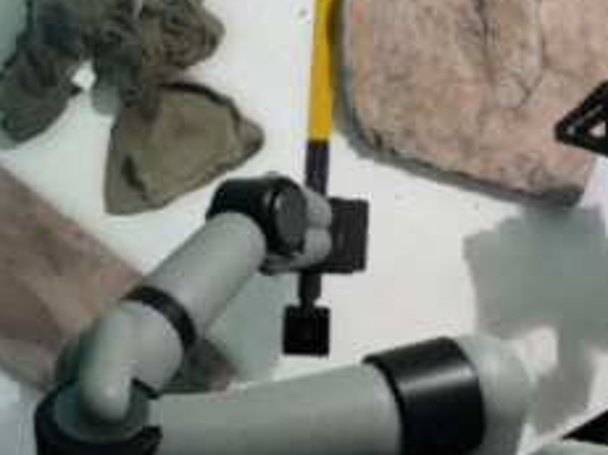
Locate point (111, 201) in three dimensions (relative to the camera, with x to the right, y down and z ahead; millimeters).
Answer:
(-187, -25, 1644)

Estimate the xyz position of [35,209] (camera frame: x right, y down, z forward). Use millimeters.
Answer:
(-258, -17, 1633)

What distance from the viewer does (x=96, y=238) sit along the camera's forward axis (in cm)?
163.2

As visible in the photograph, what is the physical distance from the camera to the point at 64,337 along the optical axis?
162.5 centimetres

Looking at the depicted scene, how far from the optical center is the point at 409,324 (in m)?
1.631

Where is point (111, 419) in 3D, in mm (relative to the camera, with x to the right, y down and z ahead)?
(-124, 125, 1085)

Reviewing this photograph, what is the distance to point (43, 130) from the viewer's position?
1.644 metres

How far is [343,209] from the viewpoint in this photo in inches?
58.79

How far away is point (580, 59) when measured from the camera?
5.309 ft

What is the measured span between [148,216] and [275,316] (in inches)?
6.18

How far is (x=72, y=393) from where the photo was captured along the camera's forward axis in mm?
1112

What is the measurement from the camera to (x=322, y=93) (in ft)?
5.412

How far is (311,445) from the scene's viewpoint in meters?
1.106
